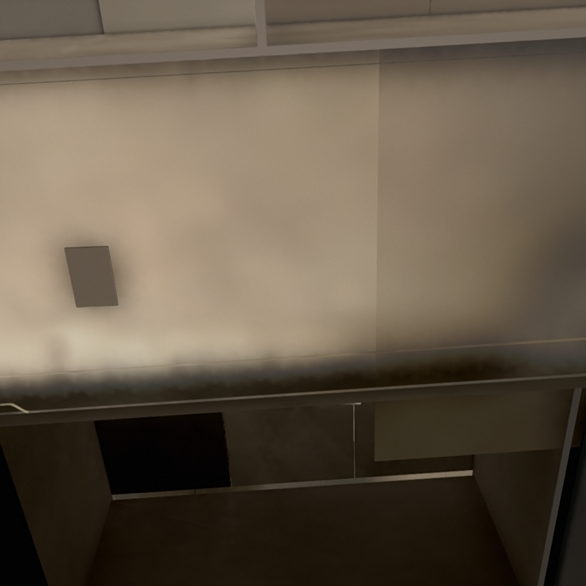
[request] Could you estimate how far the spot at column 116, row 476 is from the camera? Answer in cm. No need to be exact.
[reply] The camera is 211 centimeters from the spot at column 116, row 476.
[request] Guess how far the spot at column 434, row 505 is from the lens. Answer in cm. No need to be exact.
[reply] Its depth is about 204 centimeters.
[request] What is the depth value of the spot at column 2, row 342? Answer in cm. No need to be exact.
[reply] Close to 124 centimeters.
